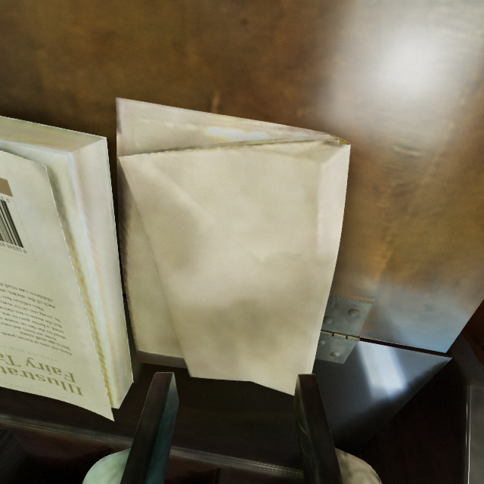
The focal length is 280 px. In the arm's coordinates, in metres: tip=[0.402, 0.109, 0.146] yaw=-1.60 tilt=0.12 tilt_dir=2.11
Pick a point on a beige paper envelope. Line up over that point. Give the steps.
Beige paper envelope: at (231, 192)
Spot straight below the gripper: (247, 291)
Offset right in the image ≈ -0.007 m
Offset up in the image ≈ 0.061 m
Image right, in the arm's axes = (cos(yaw), sin(yaw)) = (cos(-1.60), sin(-1.60)) = (-0.029, -1.000)
Image up, in the arm's axes = (-sin(yaw), cos(yaw)) = (1.000, -0.029)
Move = offset right · image right + offset up · image up = -0.007 · (-0.029, -1.000) + 0.061 · (1.000, -0.029) = (0.061, 0.005) m
Goal = tip + move = (0.402, 0.109) + (0.061, 0.005) = (0.463, 0.114) m
Distance to move = √(0.061² + 0.005²) = 0.061 m
Lined up already (within 0.02 m)? 0.061 ≥ 0.02, so no
